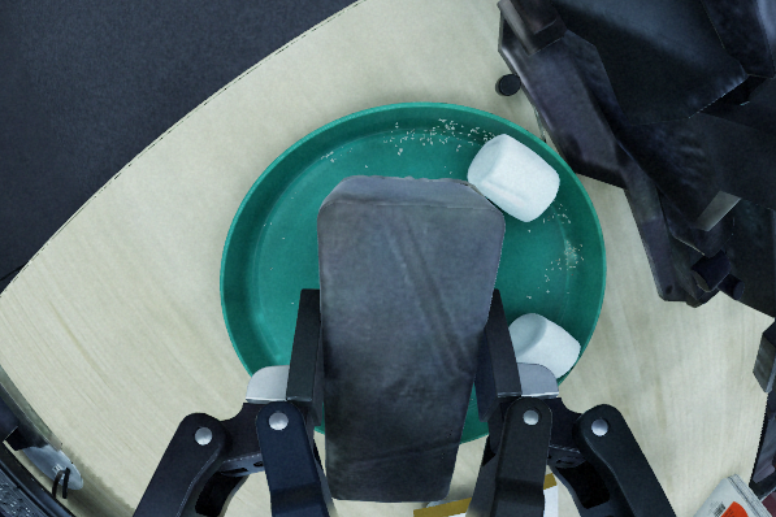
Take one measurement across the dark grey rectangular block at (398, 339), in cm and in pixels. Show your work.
Actual size ≈ 4.6 cm
Endpoints: (322, 339), (482, 339)
Size in the image = 482 - 322 = 160 px
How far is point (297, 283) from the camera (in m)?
0.188
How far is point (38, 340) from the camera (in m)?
0.209
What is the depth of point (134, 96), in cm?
89.1
